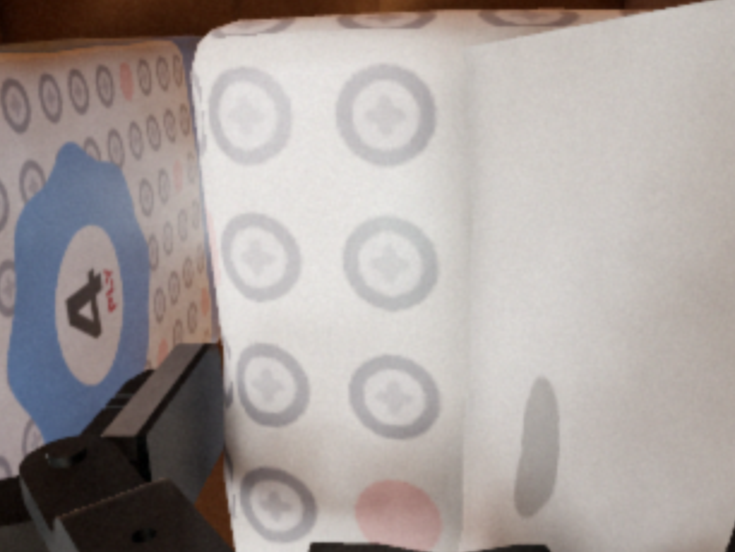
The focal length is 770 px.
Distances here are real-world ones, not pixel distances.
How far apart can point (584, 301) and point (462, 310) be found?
33 millimetres

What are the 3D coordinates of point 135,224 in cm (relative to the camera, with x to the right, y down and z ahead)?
(-8.4, -1.9, 28.4)

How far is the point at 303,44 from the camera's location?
10.9 cm

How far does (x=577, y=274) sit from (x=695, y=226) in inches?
0.84

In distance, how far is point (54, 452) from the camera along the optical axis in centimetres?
10.4

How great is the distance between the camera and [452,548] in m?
0.126

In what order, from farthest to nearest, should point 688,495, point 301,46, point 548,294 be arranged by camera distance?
point 301,46 → point 548,294 → point 688,495

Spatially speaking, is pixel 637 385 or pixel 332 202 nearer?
pixel 637 385

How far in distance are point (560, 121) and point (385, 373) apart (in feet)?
0.175

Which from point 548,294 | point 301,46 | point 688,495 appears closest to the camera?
point 688,495

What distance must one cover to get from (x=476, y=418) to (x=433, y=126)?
43 millimetres

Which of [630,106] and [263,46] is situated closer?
[630,106]

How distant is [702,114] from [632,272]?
19 mm

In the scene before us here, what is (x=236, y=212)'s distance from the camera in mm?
118

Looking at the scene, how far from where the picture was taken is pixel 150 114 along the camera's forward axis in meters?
0.305

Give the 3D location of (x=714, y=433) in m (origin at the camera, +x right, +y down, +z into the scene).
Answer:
(0.028, 0.013, 0.061)

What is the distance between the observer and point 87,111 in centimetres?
24.8

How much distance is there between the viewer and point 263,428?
0.129 meters

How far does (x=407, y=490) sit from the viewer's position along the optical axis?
0.411 feet

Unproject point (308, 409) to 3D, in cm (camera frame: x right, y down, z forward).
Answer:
(-0.9, 2.1, 12.5)

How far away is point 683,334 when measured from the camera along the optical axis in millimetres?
66
